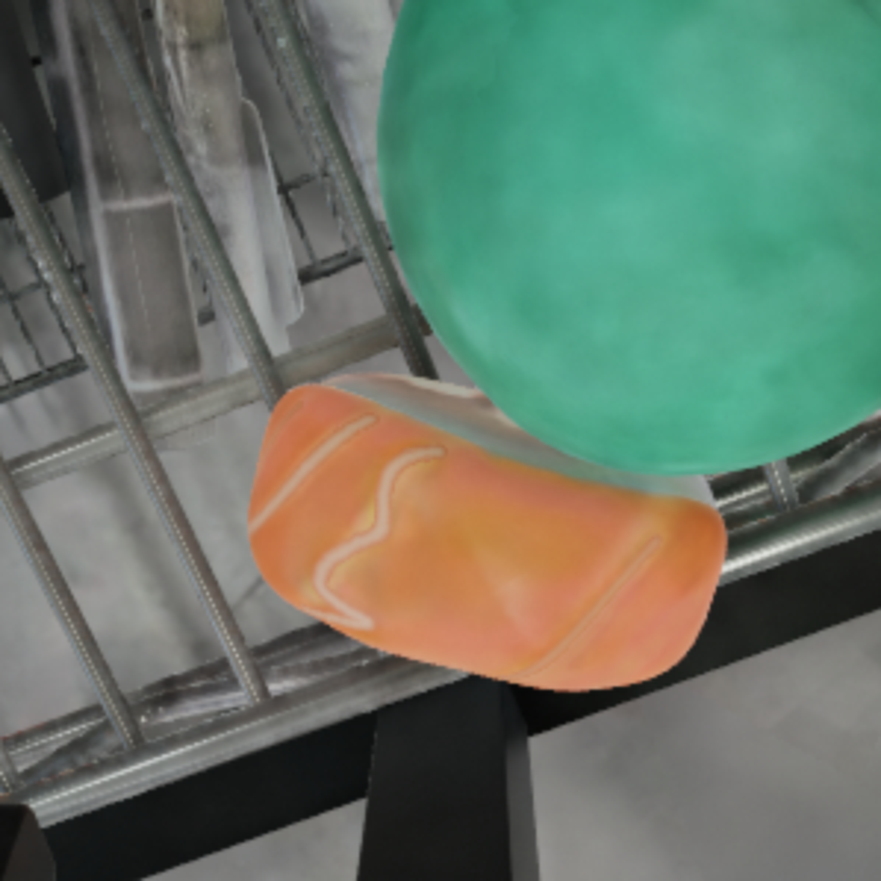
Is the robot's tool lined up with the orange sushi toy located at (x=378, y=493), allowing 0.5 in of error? No
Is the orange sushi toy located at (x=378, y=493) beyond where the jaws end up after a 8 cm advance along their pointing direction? No
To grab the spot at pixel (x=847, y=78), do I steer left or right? I'm going with right.
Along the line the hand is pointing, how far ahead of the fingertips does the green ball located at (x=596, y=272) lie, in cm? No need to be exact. Roughly 5 cm ahead of the tips.
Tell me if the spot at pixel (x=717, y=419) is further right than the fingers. Yes
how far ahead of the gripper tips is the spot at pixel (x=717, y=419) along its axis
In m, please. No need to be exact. 0.05 m along the approach axis.
